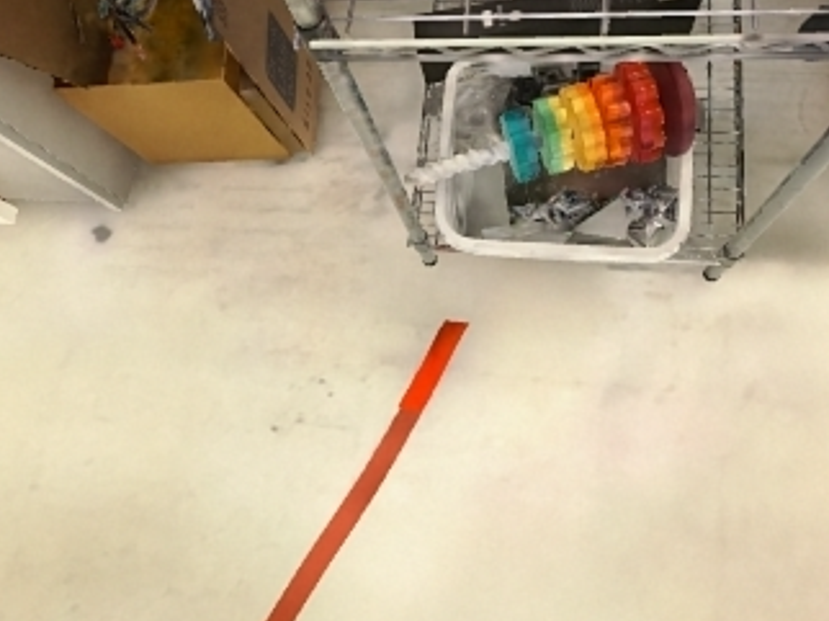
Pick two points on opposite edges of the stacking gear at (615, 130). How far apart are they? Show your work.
Actual size ≈ 12.2 cm
Opposite edges: (603, 74), (623, 162)
Size in pixels = √((623 - 603)² + (162 - 74)²) = 90 px
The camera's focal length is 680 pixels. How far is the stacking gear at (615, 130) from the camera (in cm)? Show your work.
Depth = focal length × actual size / size in pixels = 680 × 12.2 / 90 = 92.2 cm
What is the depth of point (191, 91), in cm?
114.1
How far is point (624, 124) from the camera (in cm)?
91.5
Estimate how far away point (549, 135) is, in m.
0.919
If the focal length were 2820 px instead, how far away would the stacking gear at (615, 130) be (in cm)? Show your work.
Depth = focal length × actual size / size in pixels = 2820 × 12.2 / 90 = 382.3 cm
